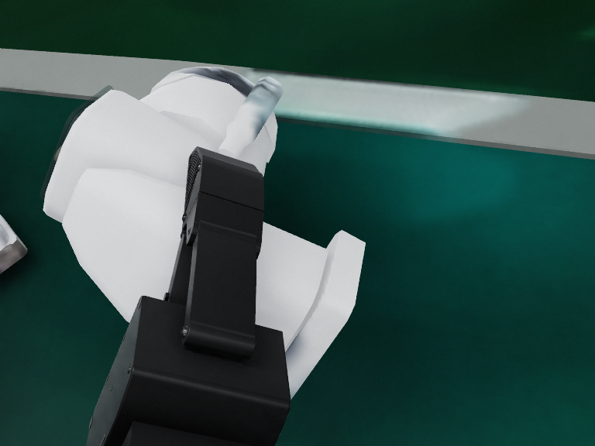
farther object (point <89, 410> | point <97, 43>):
Point <97, 43>.
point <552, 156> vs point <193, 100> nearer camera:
Point <193, 100>.
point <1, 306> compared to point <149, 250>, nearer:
Point <149, 250>.
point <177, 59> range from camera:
599 millimetres.
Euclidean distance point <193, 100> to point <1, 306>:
223 millimetres.
